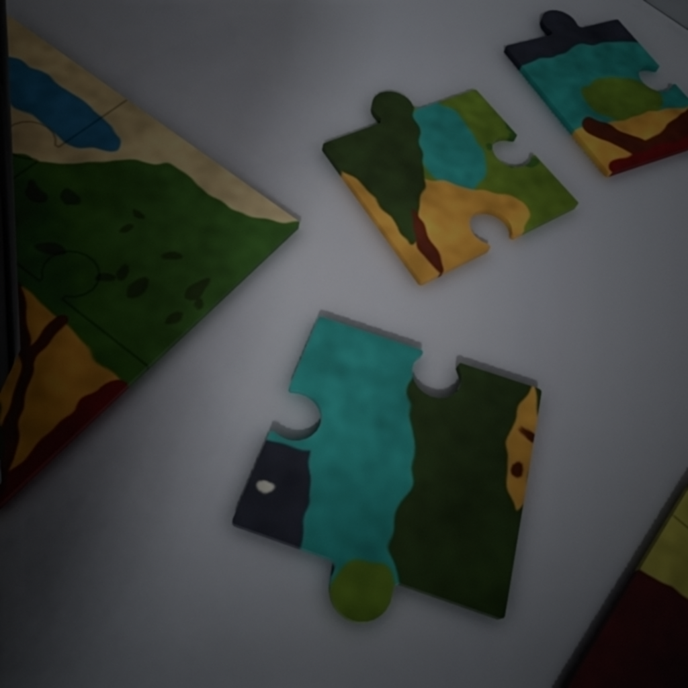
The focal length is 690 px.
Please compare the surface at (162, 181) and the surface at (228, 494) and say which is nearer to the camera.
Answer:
The surface at (228, 494).
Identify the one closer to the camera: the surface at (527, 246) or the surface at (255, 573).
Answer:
The surface at (255, 573).
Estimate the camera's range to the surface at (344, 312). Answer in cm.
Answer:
17.4 cm.
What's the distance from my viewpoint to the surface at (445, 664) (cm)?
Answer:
14.0 cm.
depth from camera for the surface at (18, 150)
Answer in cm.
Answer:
17.7 cm.
